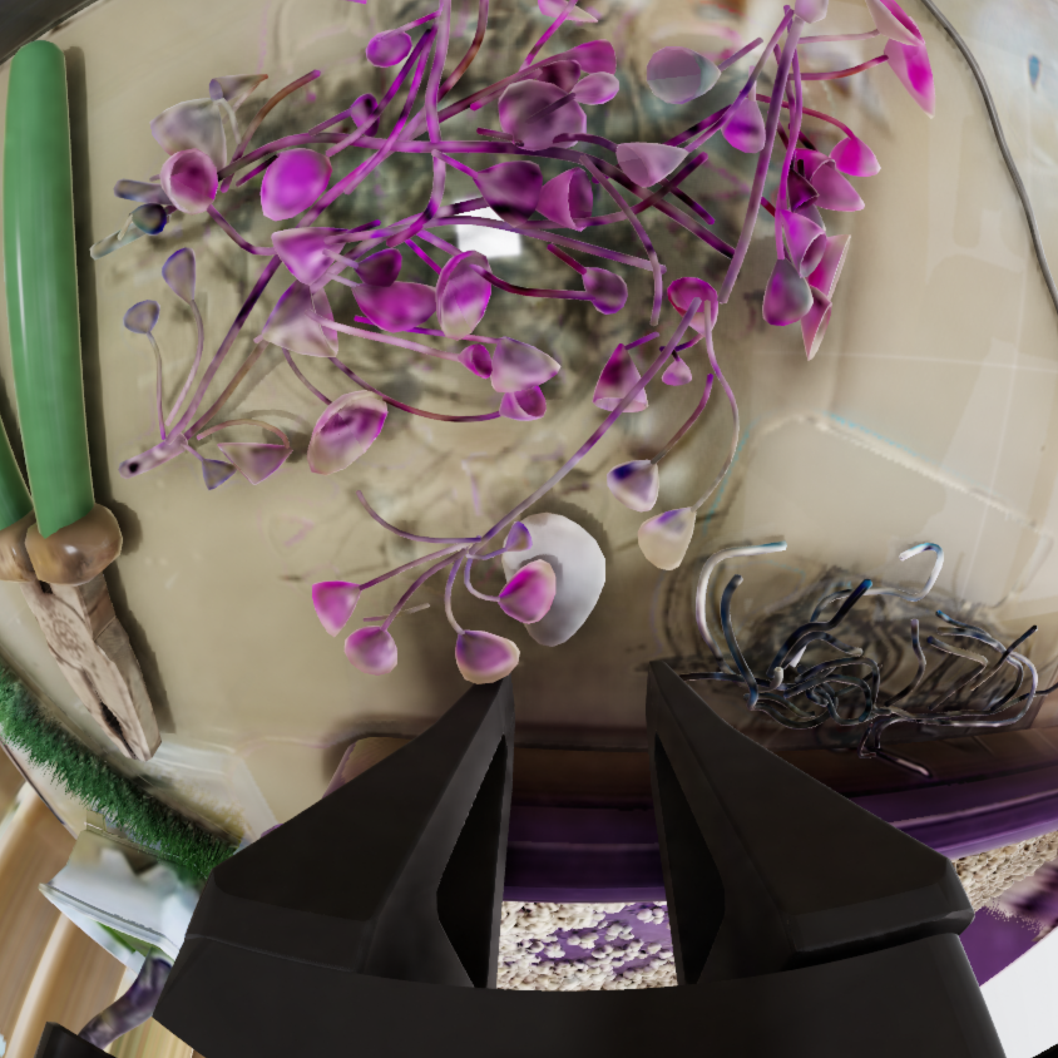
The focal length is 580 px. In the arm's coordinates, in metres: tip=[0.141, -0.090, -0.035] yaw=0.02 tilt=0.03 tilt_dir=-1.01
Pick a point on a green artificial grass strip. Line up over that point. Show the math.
Green artificial grass strip: pixel (59, 731)
Spot straight below the gripper: (578, 645)
Gap right in the image ≈ -0.191 m
Gap up in the image ≈ -0.044 m
Image right, in the arm's axes = (cos(yaw), sin(yaw)) = (cos(0.02), sin(0.02)) = (1.000, 0.020)
Image up, in the arm's axes = (-sin(yaw), cos(yaw)) = (-0.020, 1.000)
Move = gap right · image right + gap up · image up = -0.191 · (1.000, 0.020) + (-0.044) · (-0.020, 1.000) = (-0.190, -0.048) m
New position = tip + move = (0.141, -0.090) + (-0.190, -0.048) = (-0.049, -0.138) m
Length of the move = √((-0.190)² + (-0.048)²) = 0.196 m
Lined up to begin with (within 0.02 m)? 0.196 ≥ 0.02, so no
